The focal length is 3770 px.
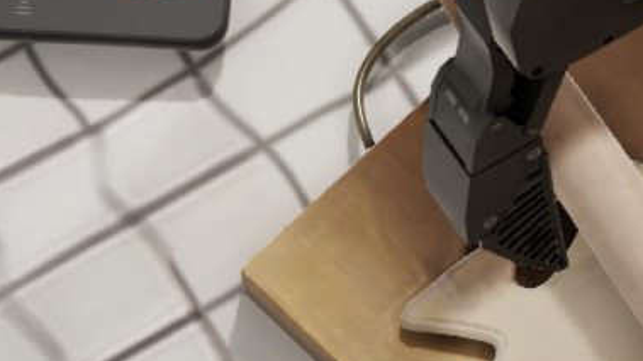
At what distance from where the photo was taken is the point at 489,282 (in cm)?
119.1

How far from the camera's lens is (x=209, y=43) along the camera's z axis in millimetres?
1233

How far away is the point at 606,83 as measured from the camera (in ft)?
4.00

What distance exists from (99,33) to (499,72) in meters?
0.24

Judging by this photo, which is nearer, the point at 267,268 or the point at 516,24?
the point at 516,24

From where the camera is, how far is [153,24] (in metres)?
1.23

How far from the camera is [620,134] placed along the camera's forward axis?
3.978ft

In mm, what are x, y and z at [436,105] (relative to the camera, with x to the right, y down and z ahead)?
(33, -21, 1064)

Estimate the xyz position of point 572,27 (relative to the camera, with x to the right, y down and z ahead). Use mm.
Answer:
(67, -40, 998)

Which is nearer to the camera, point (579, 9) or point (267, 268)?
point (579, 9)

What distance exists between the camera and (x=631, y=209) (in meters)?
1.17

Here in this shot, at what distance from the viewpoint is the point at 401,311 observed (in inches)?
47.05

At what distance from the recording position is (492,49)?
1022 mm

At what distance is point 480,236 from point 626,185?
10.0 cm

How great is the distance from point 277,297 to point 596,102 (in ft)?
0.40

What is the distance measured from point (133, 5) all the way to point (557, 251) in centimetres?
19.3

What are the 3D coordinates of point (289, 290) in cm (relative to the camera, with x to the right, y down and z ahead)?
(-1.0, 3.5, 119.9)

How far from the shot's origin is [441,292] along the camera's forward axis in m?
1.19

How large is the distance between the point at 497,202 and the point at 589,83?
5.90 inches
